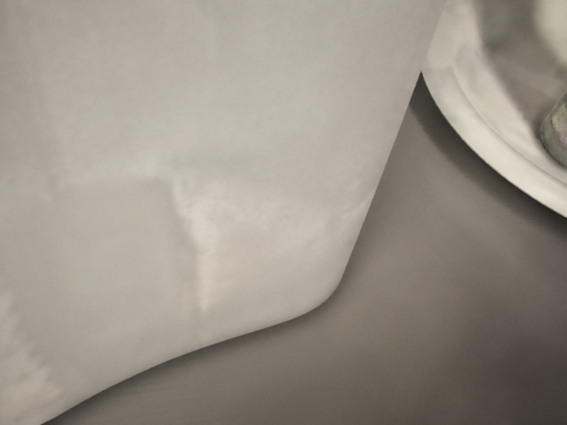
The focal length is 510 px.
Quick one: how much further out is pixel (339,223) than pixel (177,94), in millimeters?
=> 60 mm.
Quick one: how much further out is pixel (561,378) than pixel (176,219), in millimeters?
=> 71 mm.
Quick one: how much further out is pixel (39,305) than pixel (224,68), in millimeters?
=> 22 mm.
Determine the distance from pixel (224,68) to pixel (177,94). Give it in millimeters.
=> 9 mm.
